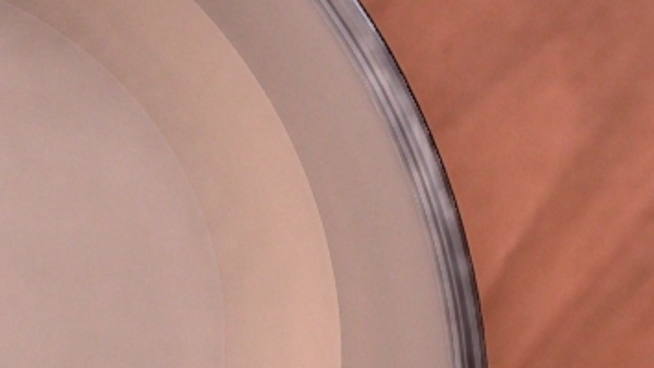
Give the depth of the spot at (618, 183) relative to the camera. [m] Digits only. 0.159
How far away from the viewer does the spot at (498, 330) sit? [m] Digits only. 0.158
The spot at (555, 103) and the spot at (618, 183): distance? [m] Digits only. 0.012
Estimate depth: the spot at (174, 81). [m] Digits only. 0.148
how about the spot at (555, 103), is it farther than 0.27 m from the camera No
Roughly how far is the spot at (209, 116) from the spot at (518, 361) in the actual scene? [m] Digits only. 0.046
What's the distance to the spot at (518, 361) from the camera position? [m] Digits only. 0.158
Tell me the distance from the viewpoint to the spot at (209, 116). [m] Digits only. 0.147
